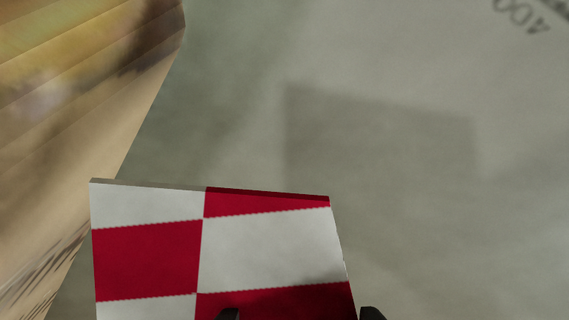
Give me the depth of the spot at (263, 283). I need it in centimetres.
Around 10.8 cm.
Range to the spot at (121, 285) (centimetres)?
Around 10.8 cm.
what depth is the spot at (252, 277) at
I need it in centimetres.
Around 10.7 cm.
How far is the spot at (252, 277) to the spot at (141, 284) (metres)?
Around 0.021 m.
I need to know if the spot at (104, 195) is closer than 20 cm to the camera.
Yep.
